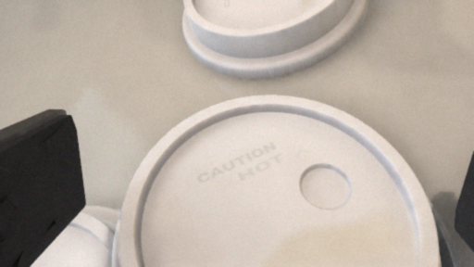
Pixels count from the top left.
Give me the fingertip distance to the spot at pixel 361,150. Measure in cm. Approx. 3.6 cm.
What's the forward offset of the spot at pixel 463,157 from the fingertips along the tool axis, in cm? Approx. 3.5 cm.
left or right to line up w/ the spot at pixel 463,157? Right.
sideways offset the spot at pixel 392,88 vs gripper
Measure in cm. 4.7 cm right.
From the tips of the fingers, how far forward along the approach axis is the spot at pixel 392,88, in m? Approx. 0.061 m.
